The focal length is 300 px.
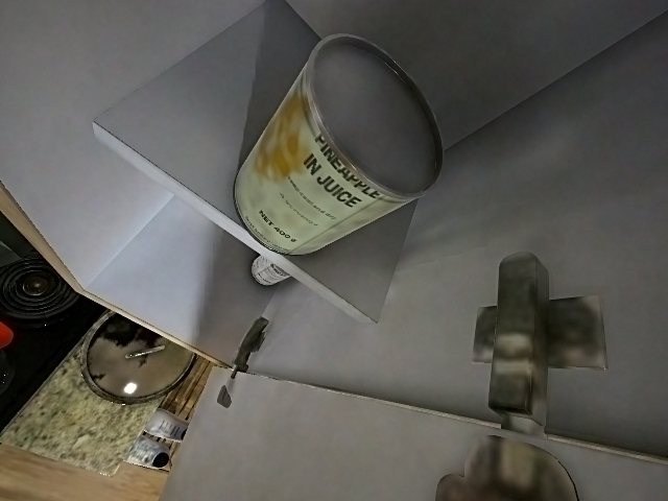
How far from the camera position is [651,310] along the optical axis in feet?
0.35

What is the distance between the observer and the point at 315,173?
0.410 feet

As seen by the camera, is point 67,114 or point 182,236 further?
point 182,236

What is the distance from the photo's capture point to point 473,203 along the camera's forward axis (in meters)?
0.23

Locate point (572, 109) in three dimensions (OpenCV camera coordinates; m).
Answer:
(0.167, -0.099, 0.206)

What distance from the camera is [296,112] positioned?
0.394 feet

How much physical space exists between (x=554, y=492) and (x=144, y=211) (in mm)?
441

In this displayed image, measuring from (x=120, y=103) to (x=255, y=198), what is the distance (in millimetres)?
95

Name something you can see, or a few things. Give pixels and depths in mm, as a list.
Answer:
- stove burner (68, 307): 802 mm

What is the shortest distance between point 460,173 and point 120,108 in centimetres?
26.0

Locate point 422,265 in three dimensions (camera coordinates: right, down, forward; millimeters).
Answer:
(70, 12, 233)

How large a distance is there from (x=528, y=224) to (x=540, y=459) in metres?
0.12

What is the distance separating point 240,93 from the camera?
0.22 m

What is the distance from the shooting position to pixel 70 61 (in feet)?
0.40

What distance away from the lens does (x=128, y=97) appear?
173 millimetres

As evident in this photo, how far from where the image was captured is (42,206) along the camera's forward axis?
0.569 ft

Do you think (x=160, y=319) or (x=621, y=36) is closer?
(x=621, y=36)

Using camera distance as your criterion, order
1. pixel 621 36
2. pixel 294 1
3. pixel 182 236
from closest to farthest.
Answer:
pixel 621 36 < pixel 294 1 < pixel 182 236
